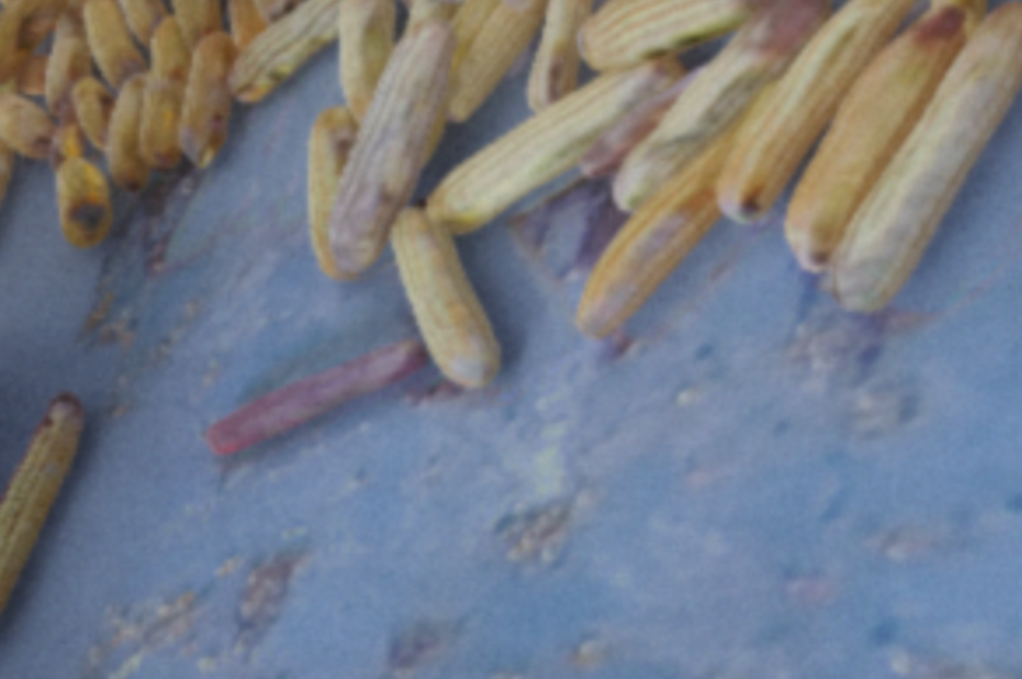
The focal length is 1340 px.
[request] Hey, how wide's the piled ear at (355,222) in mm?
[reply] That'd be about 49 mm.
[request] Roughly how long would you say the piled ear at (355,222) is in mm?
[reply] About 201 mm, I think.
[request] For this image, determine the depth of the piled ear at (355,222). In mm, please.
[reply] I'd estimate 973 mm.
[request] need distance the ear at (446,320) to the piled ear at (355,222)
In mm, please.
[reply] About 142 mm, straight-line.
